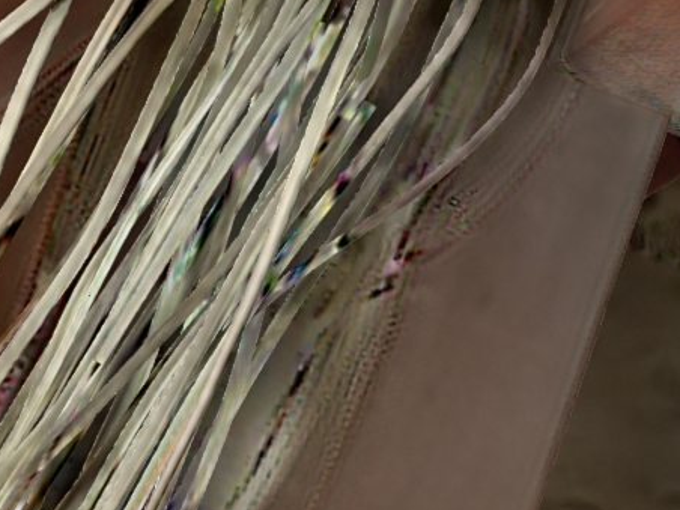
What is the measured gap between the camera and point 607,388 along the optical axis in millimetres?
677

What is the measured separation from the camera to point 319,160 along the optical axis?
0.672 ft

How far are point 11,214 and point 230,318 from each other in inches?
2.31

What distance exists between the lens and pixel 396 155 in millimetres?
229

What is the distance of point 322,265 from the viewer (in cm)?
22.4

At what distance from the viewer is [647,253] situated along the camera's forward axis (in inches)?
27.21

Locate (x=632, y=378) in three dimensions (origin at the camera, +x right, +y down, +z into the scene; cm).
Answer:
(23.8, 10.0, 67.7)

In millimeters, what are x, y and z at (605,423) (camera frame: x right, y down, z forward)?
(214, 136, 672)

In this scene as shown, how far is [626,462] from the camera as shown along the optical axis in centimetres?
66.7

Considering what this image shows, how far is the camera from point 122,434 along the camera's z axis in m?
0.196

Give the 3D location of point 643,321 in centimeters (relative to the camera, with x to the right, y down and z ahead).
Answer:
(24.8, 5.4, 68.4)

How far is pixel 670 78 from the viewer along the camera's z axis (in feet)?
0.717

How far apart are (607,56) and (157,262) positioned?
0.416 feet

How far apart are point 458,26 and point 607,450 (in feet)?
1.737

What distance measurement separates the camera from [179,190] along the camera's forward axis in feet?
0.679
